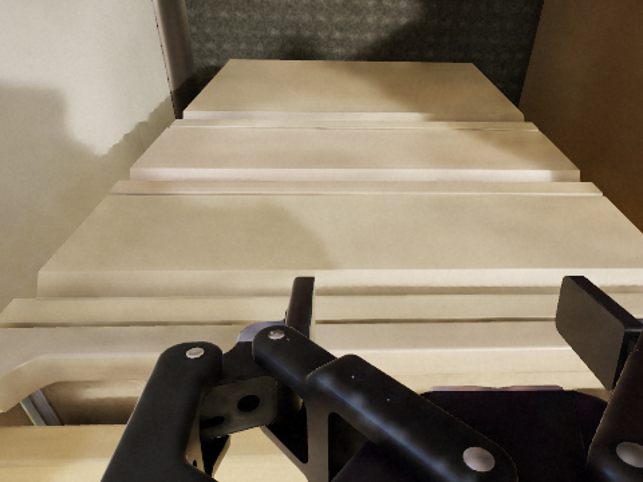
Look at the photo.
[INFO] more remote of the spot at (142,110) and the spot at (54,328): the spot at (142,110)
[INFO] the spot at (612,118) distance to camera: 48.5 cm
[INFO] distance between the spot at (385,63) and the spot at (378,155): 35.8 cm
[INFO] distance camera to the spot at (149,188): 36.2 cm
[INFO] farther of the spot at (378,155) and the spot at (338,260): the spot at (378,155)
